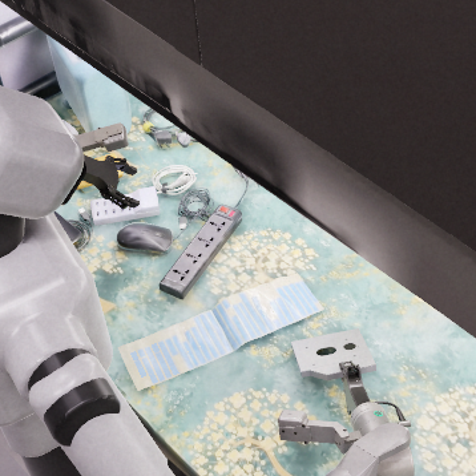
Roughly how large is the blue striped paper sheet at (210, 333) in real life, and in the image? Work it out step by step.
Real span ≈ 36.4 cm
Edges: (129, 371), (308, 288)
Span in the image = √((308 − 129)² + (371 − 288)²) = 197 px
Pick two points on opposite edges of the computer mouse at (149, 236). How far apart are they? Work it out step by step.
Real span ≈ 11.0 cm
Edges: (117, 233), (172, 239)
Span in the image = √((172 − 117)² + (239 − 233)²) = 55 px
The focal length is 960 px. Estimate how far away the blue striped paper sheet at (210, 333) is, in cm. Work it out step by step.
Depth = focal length × real span / span in the image = 960 × 36.4 / 197 = 177.4 cm
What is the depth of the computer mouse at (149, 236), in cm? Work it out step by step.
Depth = focal length × real span / span in the image = 960 × 11.0 / 55 = 192.0 cm
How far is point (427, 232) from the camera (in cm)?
104.8
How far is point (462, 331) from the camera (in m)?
1.770
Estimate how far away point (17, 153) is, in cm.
107.2
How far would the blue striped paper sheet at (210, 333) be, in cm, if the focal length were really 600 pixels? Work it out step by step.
Depth = focal length × real span / span in the image = 600 × 36.4 / 197 = 110.9 cm
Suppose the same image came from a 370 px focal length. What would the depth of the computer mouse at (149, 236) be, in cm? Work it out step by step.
Depth = focal length × real span / span in the image = 370 × 11.0 / 55 = 74.0 cm
